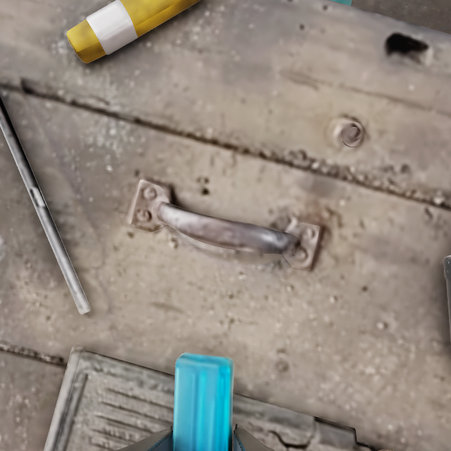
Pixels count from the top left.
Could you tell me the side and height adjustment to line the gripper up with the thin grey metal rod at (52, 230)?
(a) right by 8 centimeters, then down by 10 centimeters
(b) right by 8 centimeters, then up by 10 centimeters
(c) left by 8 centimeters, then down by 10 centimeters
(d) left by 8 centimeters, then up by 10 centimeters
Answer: (d) left by 8 centimeters, then up by 10 centimeters
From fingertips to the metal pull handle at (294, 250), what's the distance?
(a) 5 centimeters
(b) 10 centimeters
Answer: (b) 10 centimeters
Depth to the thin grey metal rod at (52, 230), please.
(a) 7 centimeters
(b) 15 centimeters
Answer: (b) 15 centimeters
